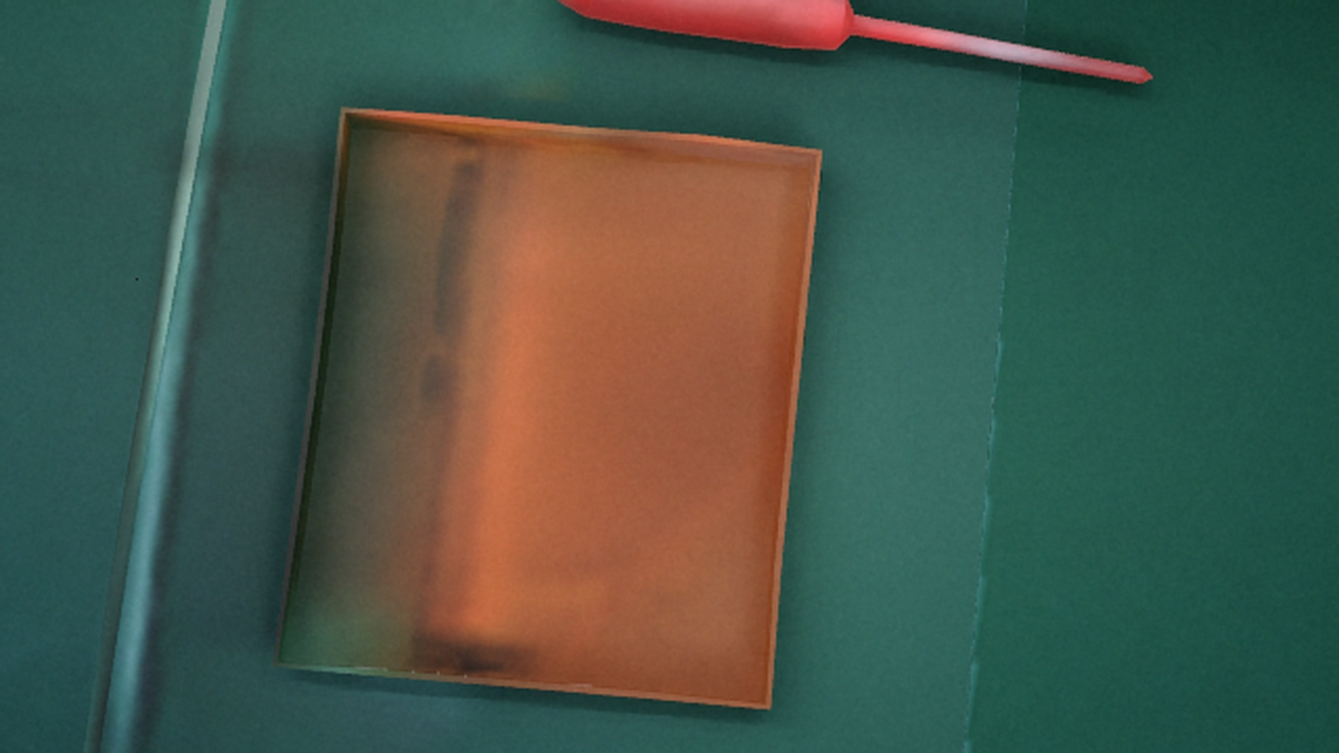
Prompt: Width of the orange tray please.
Response: 0.152 meters.

Prompt: How far into the scene is the orange tray, counting from the camera?
Response: 0.697 meters.

